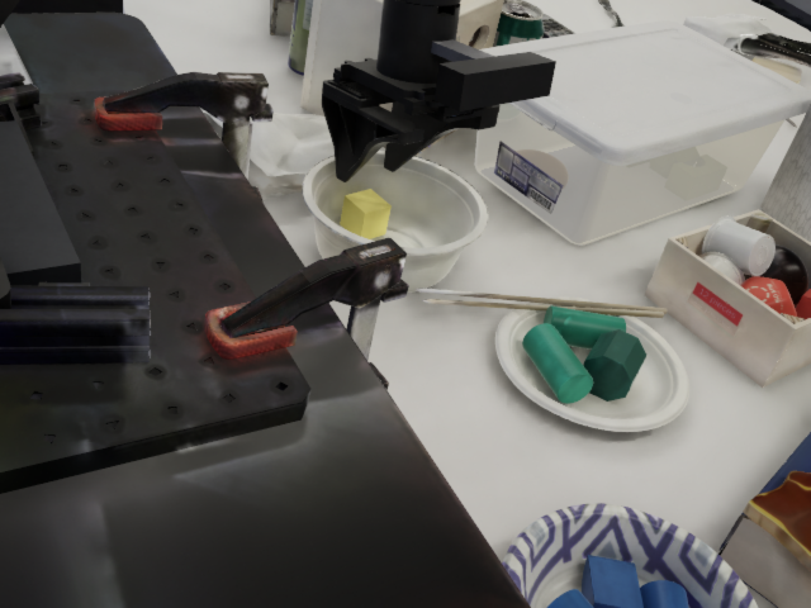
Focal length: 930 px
What's the range from the camera to the chopstick at pixel [541, 300]?
Answer:
Close to 75.5 cm.
Give me the width of the green roller at pixel [558, 374], please.
Answer:
I'd estimate 2.8 cm.
What's the z-distance of the yellow block at pixel [360, 217] from the camera?
Answer:
The camera is 78.6 cm from the yellow block at pixel [360, 217].
